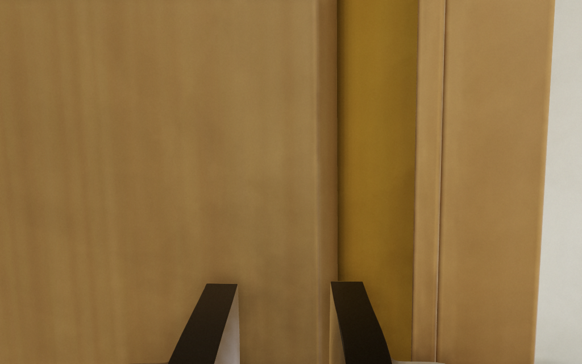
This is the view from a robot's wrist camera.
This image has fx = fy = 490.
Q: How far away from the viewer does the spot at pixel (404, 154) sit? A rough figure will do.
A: 13 cm
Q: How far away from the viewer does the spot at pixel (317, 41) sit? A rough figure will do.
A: 11 cm
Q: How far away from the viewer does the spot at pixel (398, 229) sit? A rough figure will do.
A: 13 cm
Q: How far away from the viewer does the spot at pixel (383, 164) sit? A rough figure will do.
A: 13 cm
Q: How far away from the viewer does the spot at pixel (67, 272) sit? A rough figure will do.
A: 15 cm
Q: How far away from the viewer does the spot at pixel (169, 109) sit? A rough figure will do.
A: 13 cm
